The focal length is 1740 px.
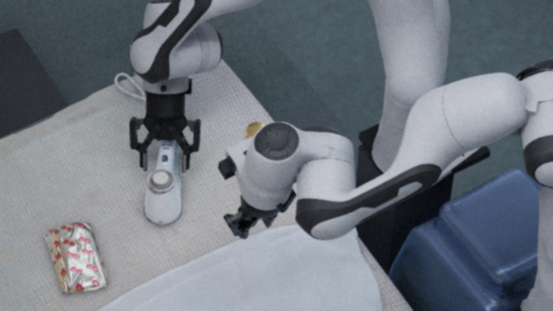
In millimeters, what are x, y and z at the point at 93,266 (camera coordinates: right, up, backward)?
(-348, -212, -3322)

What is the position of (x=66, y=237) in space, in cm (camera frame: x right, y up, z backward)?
(-40.4, -15.7, -336.1)

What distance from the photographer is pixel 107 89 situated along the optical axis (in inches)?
141.59

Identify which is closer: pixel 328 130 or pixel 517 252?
pixel 328 130

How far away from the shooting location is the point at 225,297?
10.813 ft

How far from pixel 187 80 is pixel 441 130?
2.567 ft

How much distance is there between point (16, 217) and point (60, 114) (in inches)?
10.35

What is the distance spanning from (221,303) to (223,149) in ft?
1.19

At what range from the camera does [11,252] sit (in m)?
3.36

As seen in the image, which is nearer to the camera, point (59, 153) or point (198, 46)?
point (198, 46)

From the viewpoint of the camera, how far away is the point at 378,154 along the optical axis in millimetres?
3454

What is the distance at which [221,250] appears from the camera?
3.36 meters

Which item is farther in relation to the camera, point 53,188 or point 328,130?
point 53,188

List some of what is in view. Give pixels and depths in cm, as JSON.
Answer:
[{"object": "white garment steamer", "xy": [158, 210], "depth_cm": 336.0}, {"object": "white power cord", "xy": [137, 86], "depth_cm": 358.8}, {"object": "silver foil packet", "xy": [70, 250], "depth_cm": 334.3}]

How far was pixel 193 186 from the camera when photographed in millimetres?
3452

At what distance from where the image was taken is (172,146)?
340.7 cm

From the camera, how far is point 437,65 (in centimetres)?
314.0

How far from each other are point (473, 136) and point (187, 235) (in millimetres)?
871
